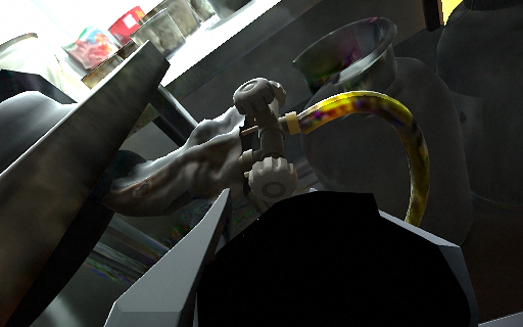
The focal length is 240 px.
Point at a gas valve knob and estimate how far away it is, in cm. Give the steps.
Pixel: (278, 178)
Opposite edges: (249, 179), (298, 179)
Span in the image = 298 - 249 = 49 px
True span ≈ 2.8 cm
Depth = focal length × true span / span in the image = 240 × 2.8 / 49 = 13.7 cm
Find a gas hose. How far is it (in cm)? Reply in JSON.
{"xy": [357, 101], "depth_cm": 16.7}
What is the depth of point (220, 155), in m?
0.183
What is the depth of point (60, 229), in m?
0.151
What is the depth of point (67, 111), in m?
0.247
